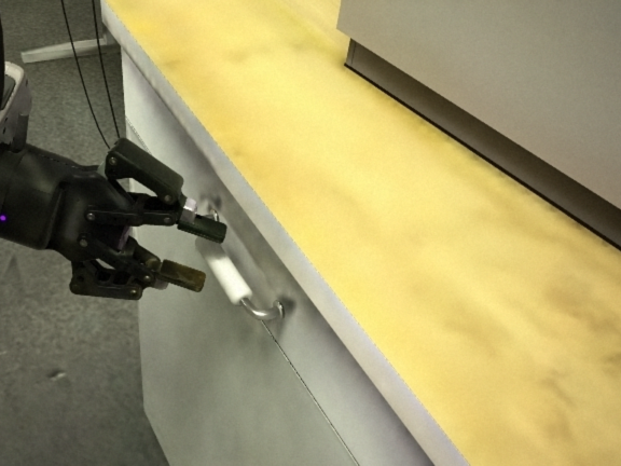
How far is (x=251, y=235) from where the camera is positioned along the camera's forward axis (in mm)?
523

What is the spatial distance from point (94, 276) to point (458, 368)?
0.314 metres

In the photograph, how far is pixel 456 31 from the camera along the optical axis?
45.9cm

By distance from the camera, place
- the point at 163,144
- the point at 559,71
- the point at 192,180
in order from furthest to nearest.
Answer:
1. the point at 163,144
2. the point at 192,180
3. the point at 559,71

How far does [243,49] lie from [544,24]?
10.79 inches

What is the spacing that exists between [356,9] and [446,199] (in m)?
0.176

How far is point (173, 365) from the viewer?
88.0cm

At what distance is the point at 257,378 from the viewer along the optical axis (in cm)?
60.5

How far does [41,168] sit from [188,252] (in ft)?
0.759

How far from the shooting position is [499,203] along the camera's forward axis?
471 mm

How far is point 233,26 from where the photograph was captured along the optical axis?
0.613 m

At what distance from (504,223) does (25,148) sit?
35.2 cm

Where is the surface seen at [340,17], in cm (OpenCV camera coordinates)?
(2.5, -17.9, 53.9)

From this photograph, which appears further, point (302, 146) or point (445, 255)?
point (302, 146)

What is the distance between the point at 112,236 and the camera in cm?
50.5

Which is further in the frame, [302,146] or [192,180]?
[192,180]

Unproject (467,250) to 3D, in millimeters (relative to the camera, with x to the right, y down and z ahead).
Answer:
(103, 12, 428)

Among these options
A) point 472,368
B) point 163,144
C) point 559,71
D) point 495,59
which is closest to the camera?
point 472,368

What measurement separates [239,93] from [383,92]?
12.5 cm

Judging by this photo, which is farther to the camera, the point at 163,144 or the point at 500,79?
the point at 163,144

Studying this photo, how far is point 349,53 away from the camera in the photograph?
0.575m

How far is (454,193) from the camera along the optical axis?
0.472m

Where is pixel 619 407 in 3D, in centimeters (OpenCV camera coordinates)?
(16.7, 9.4, 35.4)
